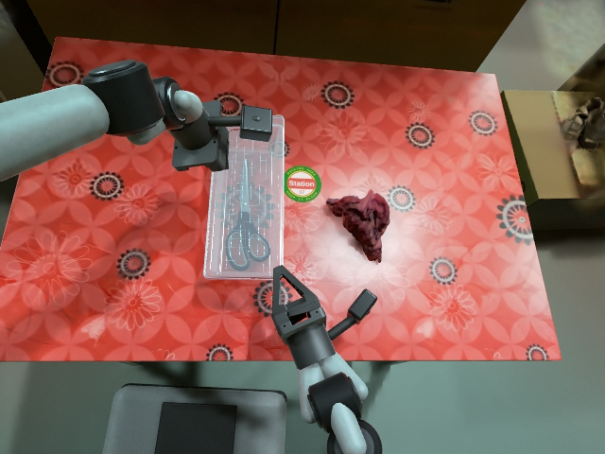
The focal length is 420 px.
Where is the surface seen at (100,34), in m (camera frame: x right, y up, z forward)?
(-0.547, 0.521, 1.131)

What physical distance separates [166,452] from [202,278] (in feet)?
2.15

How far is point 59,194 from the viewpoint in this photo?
0.71 meters

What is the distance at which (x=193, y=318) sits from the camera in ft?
2.16

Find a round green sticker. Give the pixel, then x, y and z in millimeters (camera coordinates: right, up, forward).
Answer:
(299,179), at (-6, 89, 775)

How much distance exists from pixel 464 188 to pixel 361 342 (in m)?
0.37

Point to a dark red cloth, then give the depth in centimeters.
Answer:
(366, 211), 71.9 centimeters

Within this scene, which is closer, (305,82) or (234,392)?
(305,82)

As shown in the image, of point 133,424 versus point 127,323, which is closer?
point 127,323

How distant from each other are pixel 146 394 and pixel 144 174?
683 mm

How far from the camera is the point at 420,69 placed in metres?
0.92

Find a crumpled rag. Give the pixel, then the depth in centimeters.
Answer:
(575,124), 145.8 centimeters

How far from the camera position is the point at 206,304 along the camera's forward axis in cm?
66.9

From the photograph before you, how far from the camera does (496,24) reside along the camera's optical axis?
3.686 feet

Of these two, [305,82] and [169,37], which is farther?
[169,37]

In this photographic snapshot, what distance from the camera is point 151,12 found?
1.07 metres

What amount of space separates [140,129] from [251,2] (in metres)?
0.79

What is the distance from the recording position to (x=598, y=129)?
1448 mm

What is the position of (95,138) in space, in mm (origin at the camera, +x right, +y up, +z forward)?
(-200, 85, 402)

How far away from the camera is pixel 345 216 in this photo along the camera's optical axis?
0.72 metres
